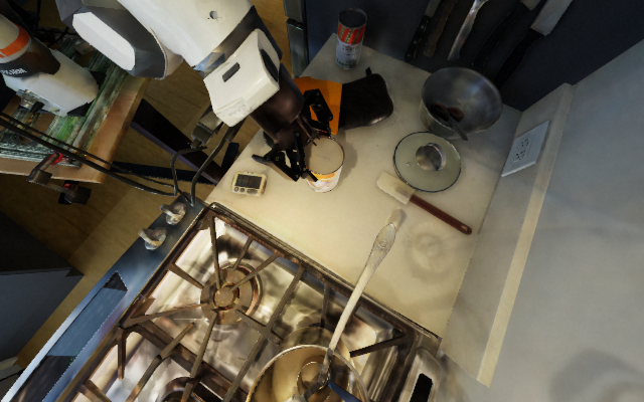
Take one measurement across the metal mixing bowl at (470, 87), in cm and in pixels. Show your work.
True size ~ 20.2 cm
Edge pixels: (420, 103), (502, 103)
Apparent size = 502 - 420 = 82 px
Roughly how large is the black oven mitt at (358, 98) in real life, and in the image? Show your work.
True size ~ 13.6 cm
Edge pixels: (352, 81), (368, 126)
Apparent size = sqrt((368 - 352)**2 + (126 - 81)**2) = 48 px
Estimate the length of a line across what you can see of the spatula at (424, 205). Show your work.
True size ~ 25.1 cm
Edge pixels: (379, 177), (470, 233)
Apparent size = sqrt((470 - 379)**2 + (233 - 177)**2) = 107 px
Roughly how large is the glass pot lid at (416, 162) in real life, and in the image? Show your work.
True size ~ 17.6 cm
Edge pixels: (392, 162), (460, 162)
Apparent size = 460 - 392 = 68 px
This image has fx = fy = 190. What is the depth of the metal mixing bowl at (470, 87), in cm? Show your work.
Distance from the camera = focal length * true size / apparent size = 190 * 20.2 / 82 = 46.8 cm
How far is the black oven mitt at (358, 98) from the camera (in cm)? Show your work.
Distance from the camera = focal length * true size / apparent size = 190 * 13.6 / 48 = 53.8 cm
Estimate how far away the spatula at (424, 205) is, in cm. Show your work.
Distance from the camera = focal length * true size / apparent size = 190 * 25.1 / 107 = 44.6 cm
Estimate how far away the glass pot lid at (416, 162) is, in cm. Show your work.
Distance from the camera = focal length * true size / apparent size = 190 * 17.6 / 68 = 49.2 cm
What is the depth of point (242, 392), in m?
0.36
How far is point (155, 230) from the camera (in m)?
0.43
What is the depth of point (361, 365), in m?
0.41
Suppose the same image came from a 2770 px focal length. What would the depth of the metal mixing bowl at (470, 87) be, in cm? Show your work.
Distance from the camera = focal length * true size / apparent size = 2770 * 20.2 / 82 = 682.4 cm
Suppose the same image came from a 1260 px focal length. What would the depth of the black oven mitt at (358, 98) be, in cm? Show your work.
Distance from the camera = focal length * true size / apparent size = 1260 * 13.6 / 48 = 357.0 cm
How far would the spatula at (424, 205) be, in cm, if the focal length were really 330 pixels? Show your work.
Distance from the camera = focal length * true size / apparent size = 330 * 25.1 / 107 = 77.4 cm
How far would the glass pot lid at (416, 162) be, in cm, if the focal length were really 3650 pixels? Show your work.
Distance from the camera = focal length * true size / apparent size = 3650 * 17.6 / 68 = 944.7 cm
